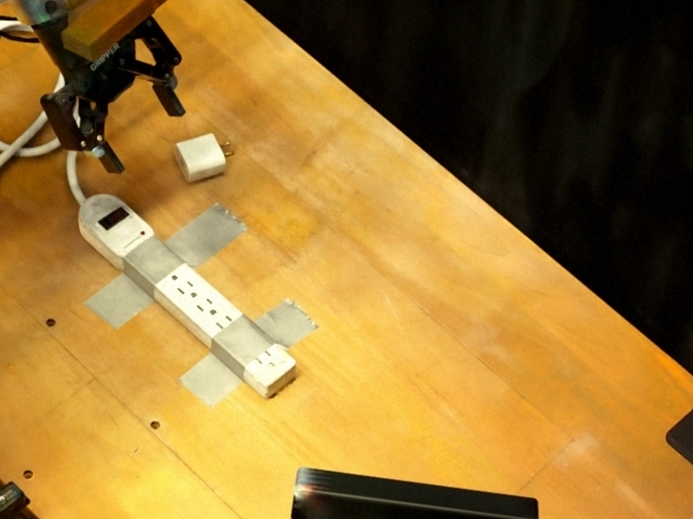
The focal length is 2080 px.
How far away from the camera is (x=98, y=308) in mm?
2109

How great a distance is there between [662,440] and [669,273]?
0.569 ft

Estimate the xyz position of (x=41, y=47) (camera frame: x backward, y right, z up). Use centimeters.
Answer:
(-230.0, -33.8, 23.5)

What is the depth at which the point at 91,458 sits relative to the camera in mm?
2009

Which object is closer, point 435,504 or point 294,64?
point 435,504

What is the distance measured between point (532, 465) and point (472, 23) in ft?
1.498

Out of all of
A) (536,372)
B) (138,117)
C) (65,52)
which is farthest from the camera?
(138,117)

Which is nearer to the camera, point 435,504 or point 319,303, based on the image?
point 435,504

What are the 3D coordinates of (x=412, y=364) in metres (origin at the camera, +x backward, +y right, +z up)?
(-2.103, 0.067, -0.106)

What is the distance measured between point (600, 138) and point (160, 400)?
20.11 inches

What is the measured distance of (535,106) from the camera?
2.144 m

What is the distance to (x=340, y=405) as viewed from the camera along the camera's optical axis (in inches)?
81.40

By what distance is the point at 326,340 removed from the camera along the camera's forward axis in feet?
6.925

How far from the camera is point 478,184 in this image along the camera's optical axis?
2288 millimetres

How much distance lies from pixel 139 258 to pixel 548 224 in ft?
1.461

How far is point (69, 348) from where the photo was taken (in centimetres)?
207.8

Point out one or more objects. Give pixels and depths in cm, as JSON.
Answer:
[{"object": "white power strip", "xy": [179, 291], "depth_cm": 209.7}, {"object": "white adapter", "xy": [193, 162], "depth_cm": 219.1}]

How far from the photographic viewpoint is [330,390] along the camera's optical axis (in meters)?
2.077
